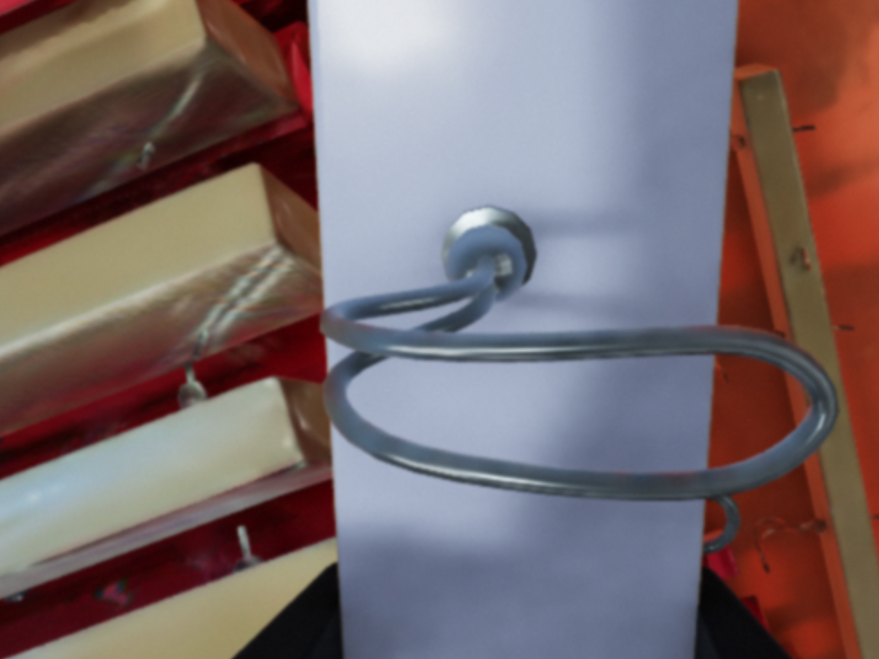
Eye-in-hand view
tool tip to the plain wood bar at (796, 292) along axis: 0.251 meters.
the plain wood bar at (796, 292) left/right of gripper: Right.
